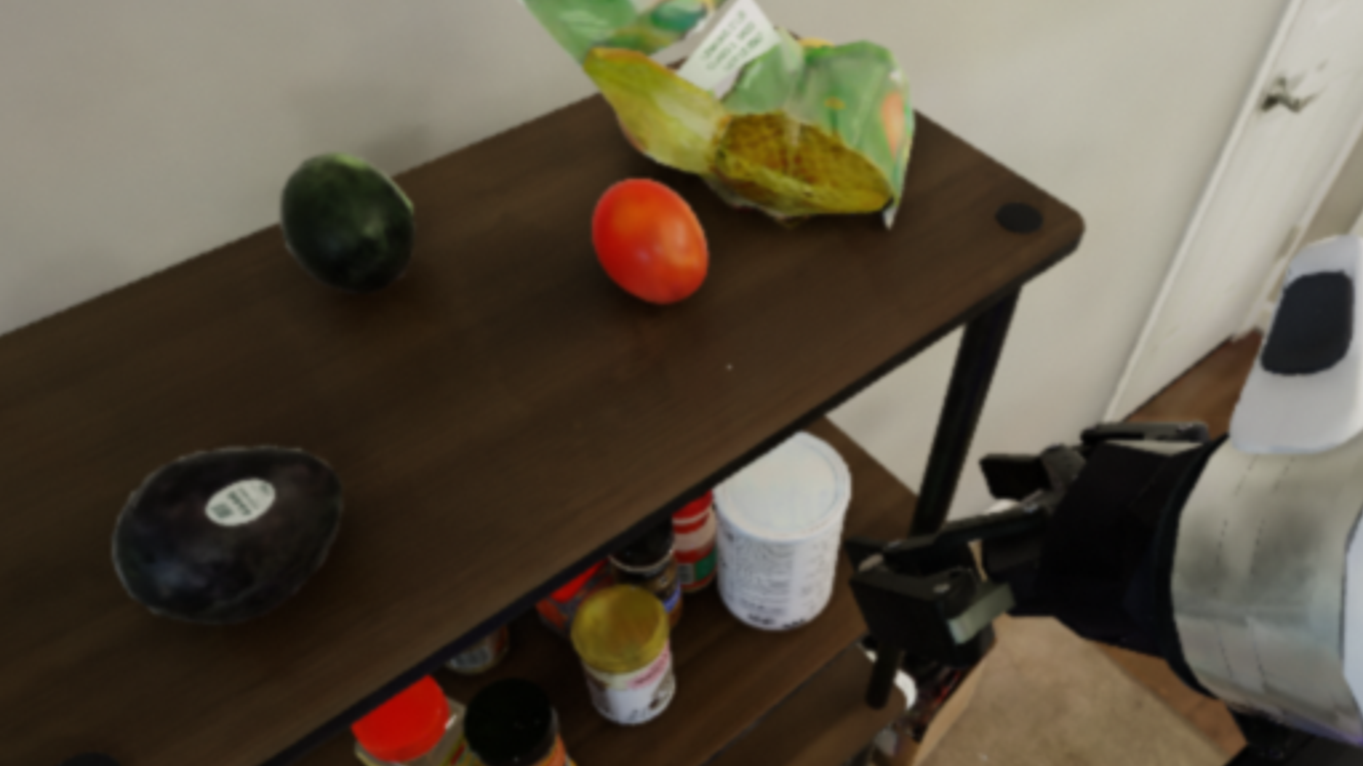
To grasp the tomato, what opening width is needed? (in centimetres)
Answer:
6.5
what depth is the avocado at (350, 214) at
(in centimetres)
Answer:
44.3
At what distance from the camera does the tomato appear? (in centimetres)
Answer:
45.4
